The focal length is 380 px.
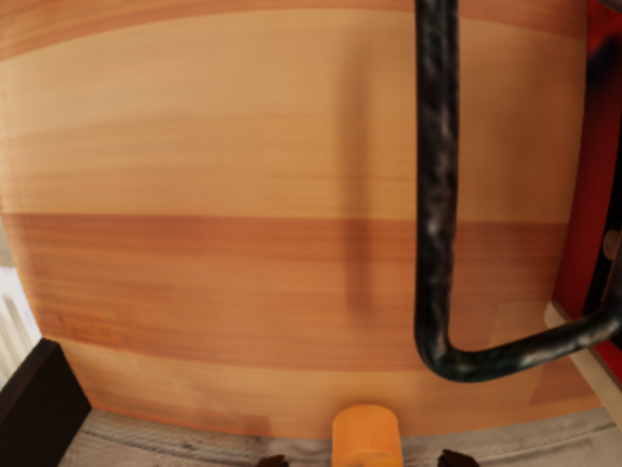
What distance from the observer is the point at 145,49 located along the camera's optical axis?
0.318ft

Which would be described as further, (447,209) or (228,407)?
(228,407)

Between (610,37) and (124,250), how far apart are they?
170 mm

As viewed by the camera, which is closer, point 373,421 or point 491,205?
point 491,205

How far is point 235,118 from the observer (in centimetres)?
10.3

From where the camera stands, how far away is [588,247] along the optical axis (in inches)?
3.70

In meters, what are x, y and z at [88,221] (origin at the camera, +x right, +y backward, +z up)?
(-0.081, -0.121, 0.004)

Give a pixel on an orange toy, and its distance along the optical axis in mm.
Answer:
(366, 438), 125 mm

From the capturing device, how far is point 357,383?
13.9 centimetres

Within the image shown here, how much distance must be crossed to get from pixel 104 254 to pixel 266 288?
0.205ft

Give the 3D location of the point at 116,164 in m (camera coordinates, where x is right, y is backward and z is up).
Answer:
(-0.065, -0.112, 0.022)

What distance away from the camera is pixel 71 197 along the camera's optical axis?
0.387ft

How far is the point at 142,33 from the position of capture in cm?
9.5

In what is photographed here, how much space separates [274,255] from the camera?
0.119m

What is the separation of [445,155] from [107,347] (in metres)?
0.153

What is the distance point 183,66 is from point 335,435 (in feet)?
0.468

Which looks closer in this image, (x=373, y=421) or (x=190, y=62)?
(x=190, y=62)

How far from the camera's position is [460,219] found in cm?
11.0
